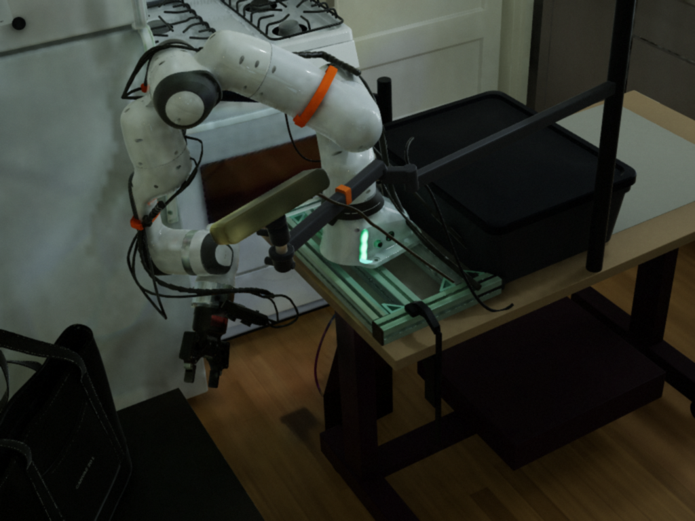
<question>Compared with pixel (203, 292), is the stove grate at (231, 7) closer to the camera? (yes/no)</question>
<answer>no</answer>
<question>How far do you reckon pixel (48, 484) is from the stove grate at (231, 7), in m? Roughly is fine.</question>
<answer>approx. 1.7m</answer>
<question>Say the depth of pixel (8, 284). Measure in m. Roughly is fine.</question>
<answer>approx. 2.4m</answer>
<question>Pixel (463, 306): more than 3m from the lens or not? (yes/no)</question>
<answer>no</answer>
<question>How far back from the lens is pixel (290, 94), in m? Roughly is fine.</question>
<answer>approx. 1.9m</answer>
<question>Please tell me the depth of pixel (632, 102) as seen from the camera. Measure in m. Roughly is fine.</question>
<answer>approx. 2.8m</answer>
<question>Quick check: how far is pixel (8, 284) from pixel (183, 491), in m? Roughly is fine.</question>
<answer>approx. 0.7m</answer>
